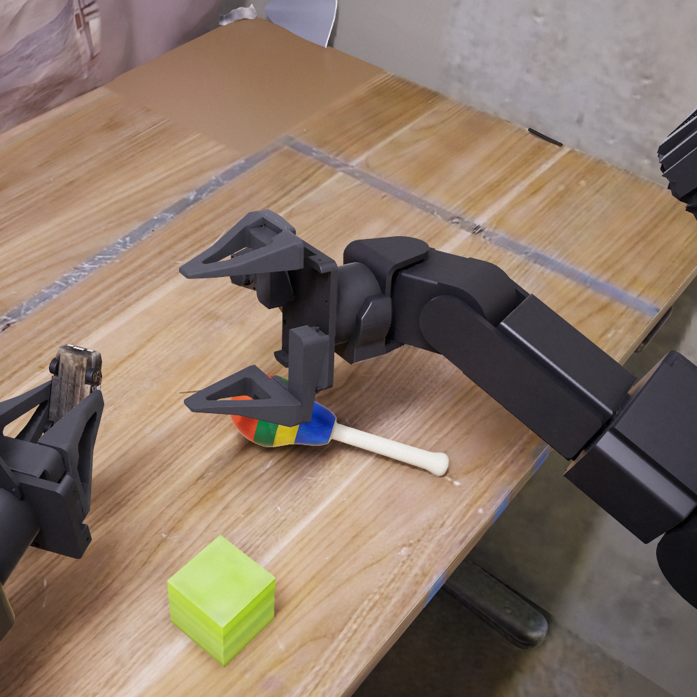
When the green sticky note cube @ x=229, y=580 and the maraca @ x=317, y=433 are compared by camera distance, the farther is the maraca.
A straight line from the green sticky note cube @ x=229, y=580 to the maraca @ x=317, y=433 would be 17.2cm long.
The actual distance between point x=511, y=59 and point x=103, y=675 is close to 88.0cm.
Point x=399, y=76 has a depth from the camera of 134.4cm.
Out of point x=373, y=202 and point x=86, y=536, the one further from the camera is point x=373, y=202.
